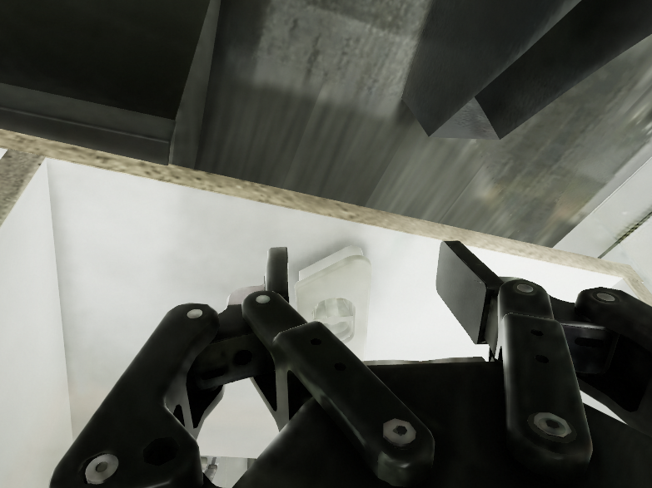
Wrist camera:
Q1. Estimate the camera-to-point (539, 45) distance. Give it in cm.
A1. 54.3

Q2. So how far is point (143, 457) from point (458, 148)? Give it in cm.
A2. 83.7

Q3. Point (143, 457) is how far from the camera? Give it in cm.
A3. 6.9

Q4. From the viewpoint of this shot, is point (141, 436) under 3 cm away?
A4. no

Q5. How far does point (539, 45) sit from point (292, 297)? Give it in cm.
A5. 49.8

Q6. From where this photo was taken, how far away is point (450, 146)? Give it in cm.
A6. 82.4

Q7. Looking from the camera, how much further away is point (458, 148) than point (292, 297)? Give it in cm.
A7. 60.0

